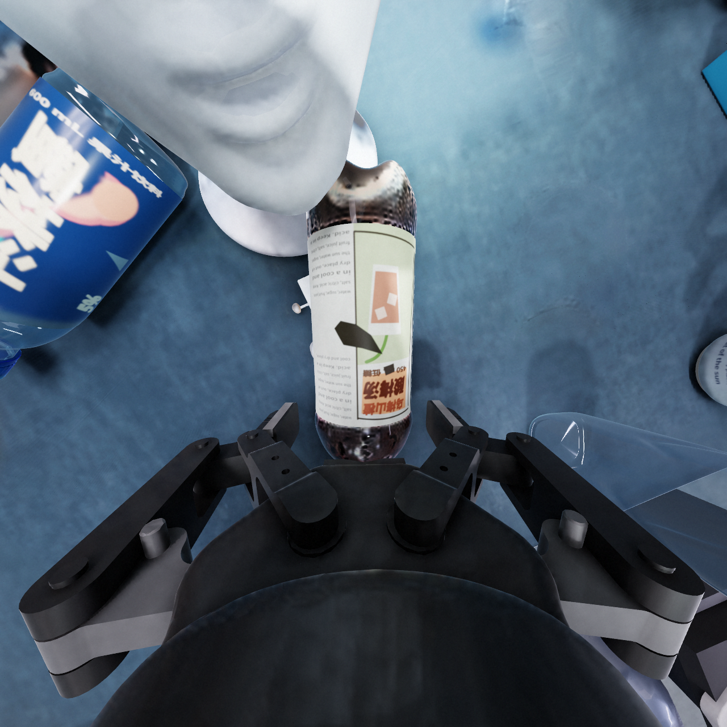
<question>Estimate the true distance between point (x=426, y=109) and the drink bottle located at (x=376, y=209). I need it in mm.</question>
<answer>163</answer>
<question>Is the drink bottle located at (x=376, y=209) in front of point (x=166, y=450), as seen from the camera?</question>
<answer>Yep.</answer>
<question>Who's closer to the camera, point (x=395, y=537) or point (x=426, y=109)?</question>
<answer>point (x=395, y=537)</answer>
<question>does point (x=103, y=214) exceed 77 millimeters in distance from the camera</question>
<answer>Yep.</answer>
<question>Need to know if point (x=492, y=189) is further from the camera than point (x=300, y=185).</question>
<answer>Yep.</answer>
<question>What is the depth value of point (x=445, y=66)? I need it in mm.</question>
<answer>178</answer>
